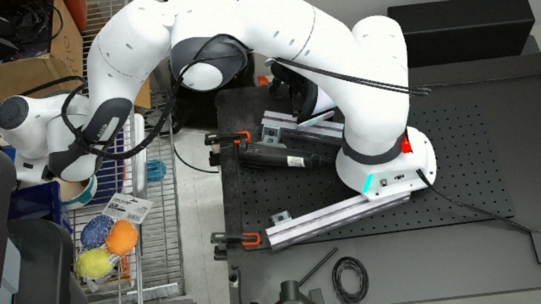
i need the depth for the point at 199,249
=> 2.27 meters
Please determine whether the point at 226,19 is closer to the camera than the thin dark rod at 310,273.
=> yep
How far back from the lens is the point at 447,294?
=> 1.36 meters
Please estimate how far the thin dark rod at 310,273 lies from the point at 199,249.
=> 0.94 meters
